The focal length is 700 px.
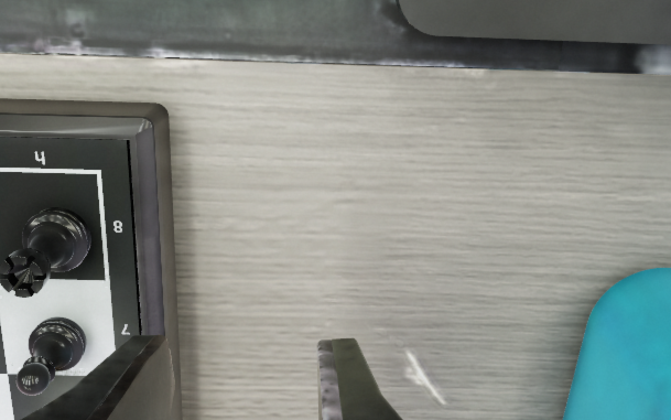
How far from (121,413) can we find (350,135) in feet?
0.40

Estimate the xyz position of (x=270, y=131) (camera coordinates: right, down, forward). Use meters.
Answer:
(-0.019, -0.023, 0.202)

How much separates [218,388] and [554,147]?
131 millimetres

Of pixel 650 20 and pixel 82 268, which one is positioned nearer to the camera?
pixel 650 20

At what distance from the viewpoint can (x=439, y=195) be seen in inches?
8.23

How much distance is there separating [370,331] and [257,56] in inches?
3.66

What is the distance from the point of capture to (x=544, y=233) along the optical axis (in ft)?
0.70

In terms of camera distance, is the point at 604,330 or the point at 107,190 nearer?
the point at 107,190

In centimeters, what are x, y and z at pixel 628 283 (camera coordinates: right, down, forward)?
(8.9, 2.2, 21.4)

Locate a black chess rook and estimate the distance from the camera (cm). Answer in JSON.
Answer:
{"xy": [64, 244], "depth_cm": 18.4}

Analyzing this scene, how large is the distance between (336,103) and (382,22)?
1.01 inches

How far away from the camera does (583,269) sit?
0.22m

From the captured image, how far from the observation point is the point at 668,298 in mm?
200

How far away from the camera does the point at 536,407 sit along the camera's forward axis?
0.770ft

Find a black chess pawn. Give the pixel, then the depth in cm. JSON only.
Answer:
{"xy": [62, 354], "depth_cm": 19.6}

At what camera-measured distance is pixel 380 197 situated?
20.9 centimetres

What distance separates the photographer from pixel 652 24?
16.3 centimetres

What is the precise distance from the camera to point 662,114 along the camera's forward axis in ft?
0.66

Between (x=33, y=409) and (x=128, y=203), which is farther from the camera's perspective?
(x=33, y=409)
